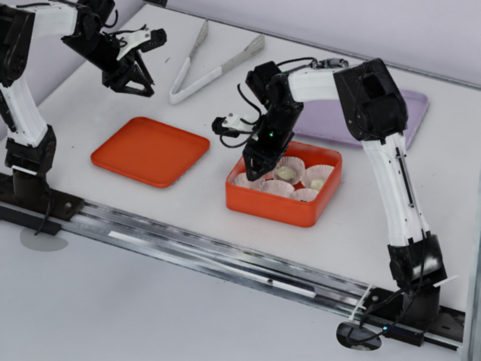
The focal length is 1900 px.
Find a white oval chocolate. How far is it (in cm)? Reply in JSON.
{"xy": [282, 170], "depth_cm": 370.1}
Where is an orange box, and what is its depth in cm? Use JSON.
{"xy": [313, 153], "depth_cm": 372.7}
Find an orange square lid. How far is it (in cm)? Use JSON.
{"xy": [133, 145], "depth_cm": 381.6}
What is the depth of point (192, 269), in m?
3.503
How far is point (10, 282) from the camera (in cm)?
346.1
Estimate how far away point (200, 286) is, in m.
3.454
